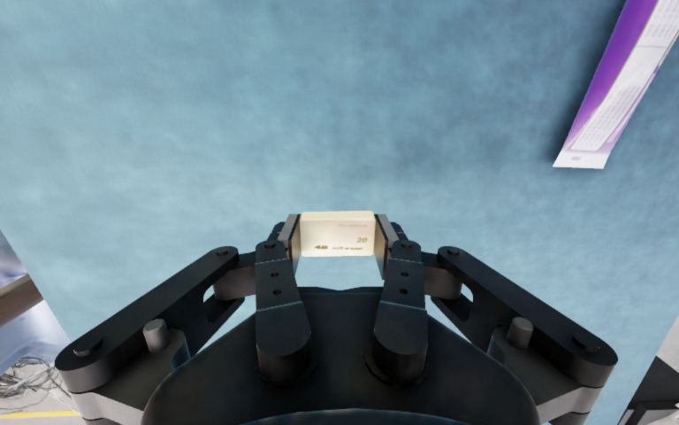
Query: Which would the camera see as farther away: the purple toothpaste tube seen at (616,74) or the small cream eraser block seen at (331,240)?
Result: the purple toothpaste tube
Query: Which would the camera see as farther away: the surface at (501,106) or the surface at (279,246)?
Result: the surface at (501,106)
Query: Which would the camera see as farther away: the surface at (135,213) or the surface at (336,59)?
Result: the surface at (135,213)
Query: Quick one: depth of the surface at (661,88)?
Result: ~8.2 inches
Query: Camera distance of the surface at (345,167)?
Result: ~8.9 inches
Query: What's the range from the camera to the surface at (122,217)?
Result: ~9.3 inches
